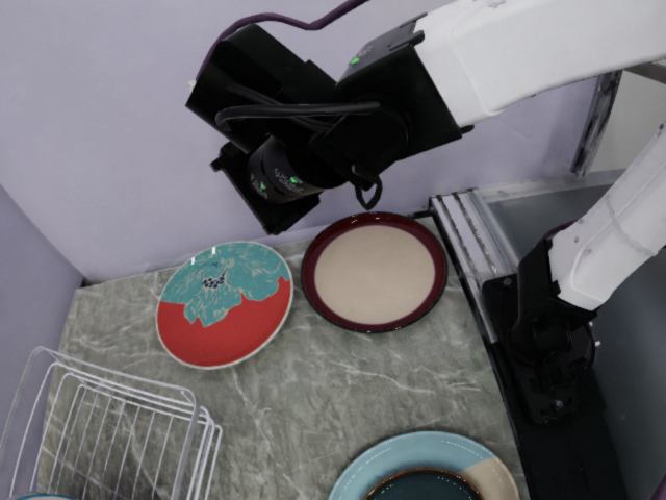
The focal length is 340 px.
[request] is the spot at (157, 4) further away than 100 mm from cam
[reply] yes
[request] How far from the beige plate at (366, 269) is the red turquoise plate at (220, 321) (millimeters)? Leave out the unit.
[reply] 222
[request] Ranking the white wire dish rack at (4, 438) and the spot at (494, 82) by distance from the camera, which comes out farther?
[reply] white wire dish rack at (4, 438)
[request] Which of these two is further from the camera: the red turquoise plate at (220, 321), the spot at (221, 52)?
[reply] red turquoise plate at (220, 321)
